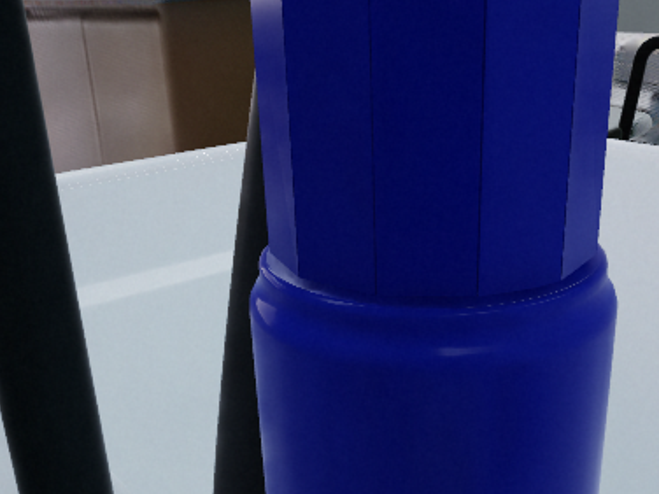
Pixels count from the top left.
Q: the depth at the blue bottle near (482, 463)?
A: Roughly 3.3 in.
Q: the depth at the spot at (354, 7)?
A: Roughly 2.9 in.
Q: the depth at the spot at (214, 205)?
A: Roughly 34.8 in.
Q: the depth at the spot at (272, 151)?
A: Roughly 3.5 in.
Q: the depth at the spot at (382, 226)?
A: Roughly 3.1 in.
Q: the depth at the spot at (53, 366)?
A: Roughly 9.2 in.
